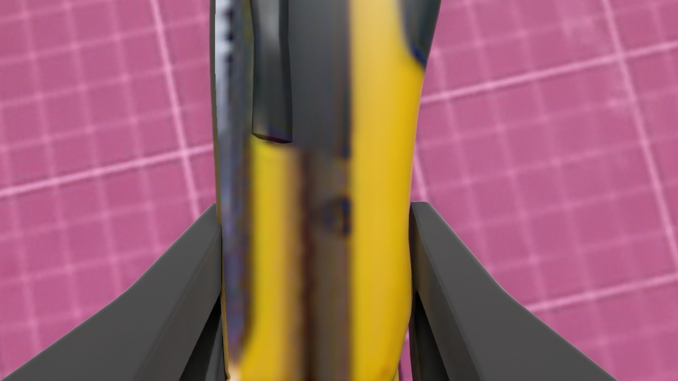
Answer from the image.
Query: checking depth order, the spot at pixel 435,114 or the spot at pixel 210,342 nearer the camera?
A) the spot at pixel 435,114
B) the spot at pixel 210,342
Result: B
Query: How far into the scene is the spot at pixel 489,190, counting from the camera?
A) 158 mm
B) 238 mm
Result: A
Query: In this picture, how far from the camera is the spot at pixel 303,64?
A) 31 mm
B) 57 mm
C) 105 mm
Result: C
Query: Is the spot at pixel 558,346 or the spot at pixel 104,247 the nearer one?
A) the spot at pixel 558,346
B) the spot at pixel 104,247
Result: A
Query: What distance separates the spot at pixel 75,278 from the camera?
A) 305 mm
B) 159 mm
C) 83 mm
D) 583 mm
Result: B
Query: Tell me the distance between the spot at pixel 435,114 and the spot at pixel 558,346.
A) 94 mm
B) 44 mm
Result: A
